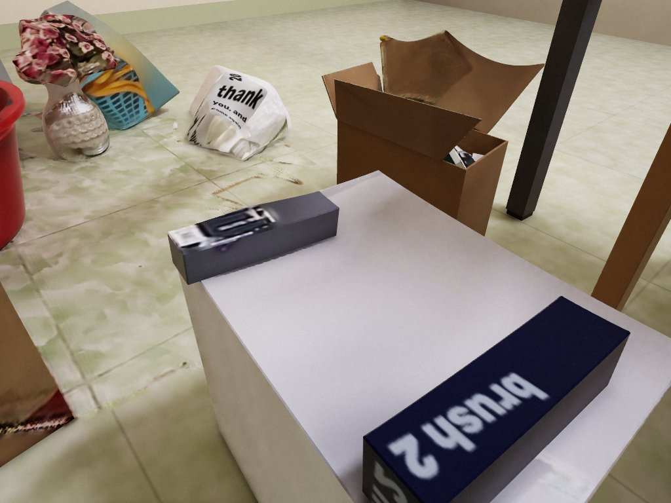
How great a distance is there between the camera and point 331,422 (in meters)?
0.25

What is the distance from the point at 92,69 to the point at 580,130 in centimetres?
132.1

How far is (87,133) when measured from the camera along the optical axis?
1.12 m

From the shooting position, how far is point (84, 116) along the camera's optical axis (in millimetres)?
1112

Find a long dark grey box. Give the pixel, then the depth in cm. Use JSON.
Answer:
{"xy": [311, 212], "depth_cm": 37.0}

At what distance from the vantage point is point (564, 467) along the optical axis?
0.23 metres

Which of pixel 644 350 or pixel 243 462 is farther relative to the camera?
pixel 243 462

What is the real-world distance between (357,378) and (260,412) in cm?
8.6

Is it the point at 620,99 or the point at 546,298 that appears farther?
the point at 620,99

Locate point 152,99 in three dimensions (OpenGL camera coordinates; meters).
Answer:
(-0.544, 0.453, -1.345)

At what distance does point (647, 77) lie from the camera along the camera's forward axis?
1.80 meters

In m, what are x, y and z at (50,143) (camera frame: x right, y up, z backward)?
(-0.709, 0.268, -1.127)

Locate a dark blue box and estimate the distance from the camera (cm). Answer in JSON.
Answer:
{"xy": [515, 416], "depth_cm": 20.3}

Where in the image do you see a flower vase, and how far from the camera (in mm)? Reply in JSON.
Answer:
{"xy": [70, 109], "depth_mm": 1094}

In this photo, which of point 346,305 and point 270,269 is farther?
point 270,269

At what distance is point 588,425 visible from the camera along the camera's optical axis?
0.811ft

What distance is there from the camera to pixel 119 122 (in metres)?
1.30

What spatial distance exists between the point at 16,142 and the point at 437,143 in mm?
760

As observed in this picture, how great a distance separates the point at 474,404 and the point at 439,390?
1.7cm

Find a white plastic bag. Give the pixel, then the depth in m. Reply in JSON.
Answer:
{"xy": [221, 103], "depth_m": 1.138}

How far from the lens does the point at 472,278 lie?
0.35m
